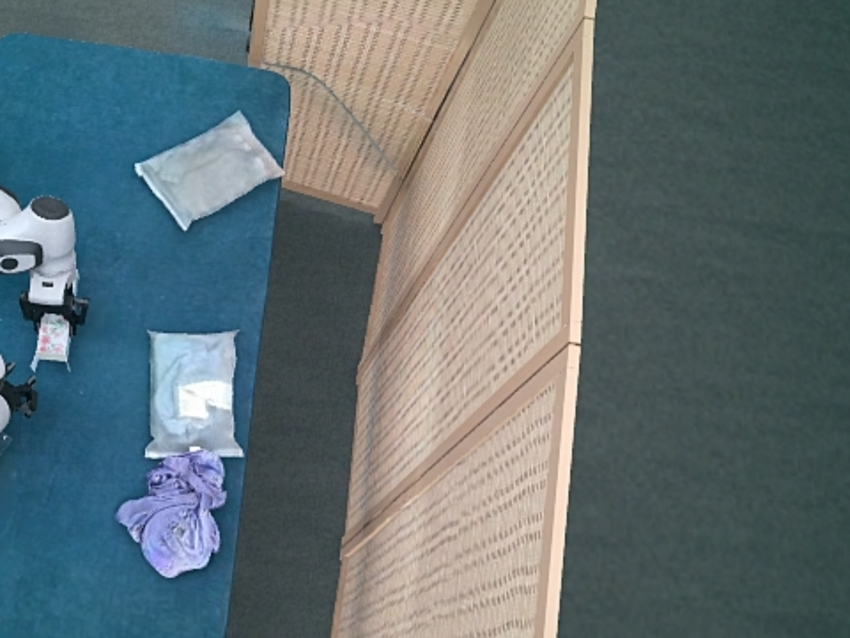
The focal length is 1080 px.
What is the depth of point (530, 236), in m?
1.61
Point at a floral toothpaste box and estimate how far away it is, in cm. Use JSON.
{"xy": [50, 332], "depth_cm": 219.3}
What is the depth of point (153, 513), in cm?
210.4
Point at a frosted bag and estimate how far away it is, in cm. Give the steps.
Location: (206, 410)
Endpoints: (150, 393), (231, 393)
Span in the image = 231 - 150 = 81 px
Physical span ≈ 16.7 cm
Depth = focal length * physical span / span in the image = 1080 * 16.7 / 81 = 222.7 cm
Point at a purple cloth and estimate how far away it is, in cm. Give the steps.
Location: (169, 532)
Endpoints: (154, 469), (217, 554)
Span in the image = sqrt((217 - 154)^2 + (554 - 469)^2) = 106 px
Physical span ≈ 21.3 cm
Depth = focal length * physical span / span in the image = 1080 * 21.3 / 106 = 217.0 cm
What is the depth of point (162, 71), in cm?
250.9
